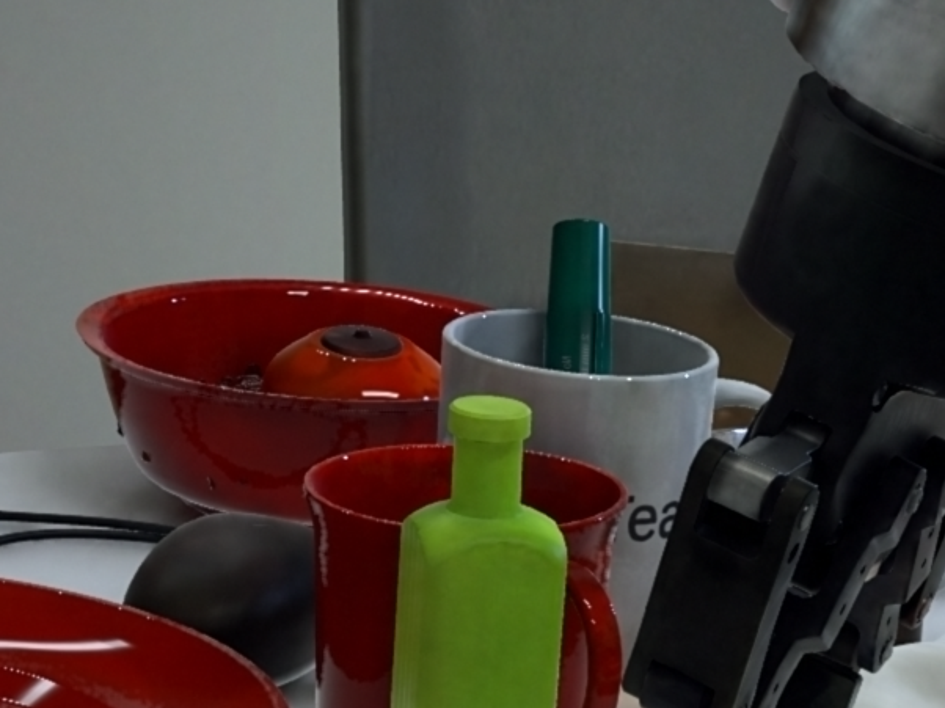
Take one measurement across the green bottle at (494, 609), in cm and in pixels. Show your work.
True span ≈ 4.7 cm
Endpoints: (397, 602), (563, 614)
Span in pixels = √((563 - 397)² + (614 - 602)²) = 166 px
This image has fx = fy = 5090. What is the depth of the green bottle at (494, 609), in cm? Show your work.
Distance = focal length · true span / span in pixels = 5090 · 4.7 / 166 = 144.1 cm
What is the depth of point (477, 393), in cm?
150.9
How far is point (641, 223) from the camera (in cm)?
215.3
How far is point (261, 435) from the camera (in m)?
1.626
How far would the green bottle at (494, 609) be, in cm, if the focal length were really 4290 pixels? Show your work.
Distance = focal length · true span / span in pixels = 4290 · 4.7 / 166 = 121.5 cm
